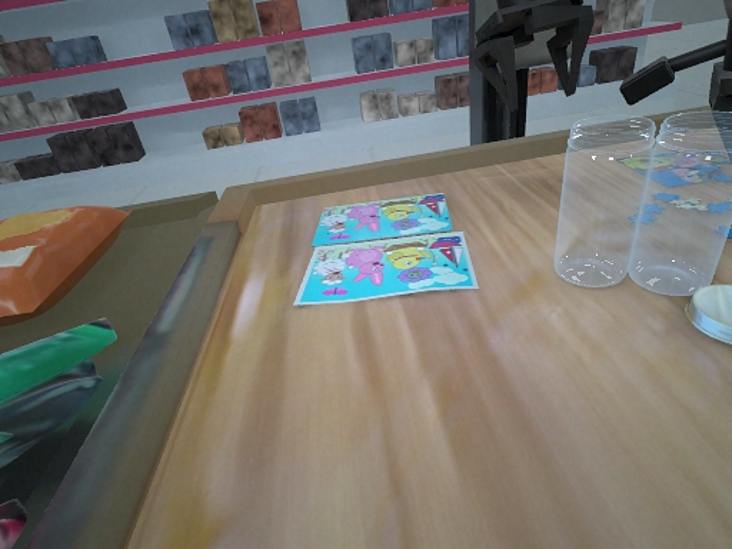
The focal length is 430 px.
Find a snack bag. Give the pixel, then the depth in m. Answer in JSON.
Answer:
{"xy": [26, 242], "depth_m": 0.434}

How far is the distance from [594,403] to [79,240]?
0.497 metres

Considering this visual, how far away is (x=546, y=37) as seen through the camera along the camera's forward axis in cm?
77.2

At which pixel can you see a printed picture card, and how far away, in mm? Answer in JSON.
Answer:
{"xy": [446, 258], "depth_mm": 407}

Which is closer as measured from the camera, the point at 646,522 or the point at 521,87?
the point at 646,522

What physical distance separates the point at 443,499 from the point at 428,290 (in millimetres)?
183

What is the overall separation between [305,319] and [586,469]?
22.3 centimetres

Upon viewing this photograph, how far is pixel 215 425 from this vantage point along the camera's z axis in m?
0.277

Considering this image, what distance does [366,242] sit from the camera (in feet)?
1.505

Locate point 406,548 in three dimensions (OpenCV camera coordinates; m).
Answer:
(0.019, 0.127, 0.200)

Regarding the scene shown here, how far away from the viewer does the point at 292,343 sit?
336 mm

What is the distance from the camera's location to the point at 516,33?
20.19 inches

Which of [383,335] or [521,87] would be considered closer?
[383,335]

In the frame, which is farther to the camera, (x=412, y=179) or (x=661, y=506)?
(x=412, y=179)

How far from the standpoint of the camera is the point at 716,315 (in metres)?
0.283

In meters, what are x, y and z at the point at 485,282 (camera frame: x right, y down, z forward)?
(0.102, 0.007, 0.370)

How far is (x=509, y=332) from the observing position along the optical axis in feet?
1.027

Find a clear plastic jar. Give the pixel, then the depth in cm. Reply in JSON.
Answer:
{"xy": [606, 165], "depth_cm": 28.8}

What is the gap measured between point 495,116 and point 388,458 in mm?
880

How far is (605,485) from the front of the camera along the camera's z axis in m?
0.212
